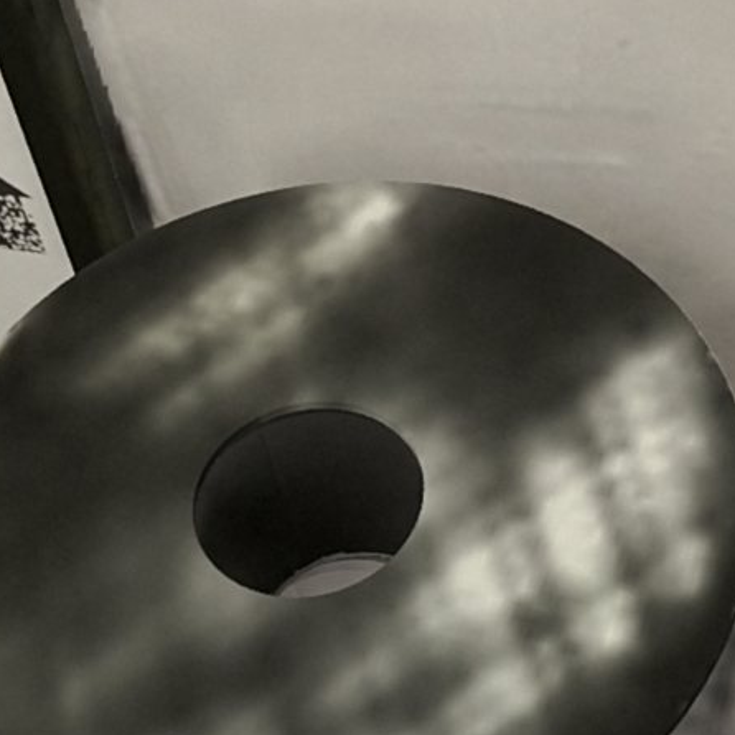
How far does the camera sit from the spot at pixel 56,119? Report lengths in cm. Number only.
60
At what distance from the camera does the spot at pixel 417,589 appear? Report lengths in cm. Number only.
38
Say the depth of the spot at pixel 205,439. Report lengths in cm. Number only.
42
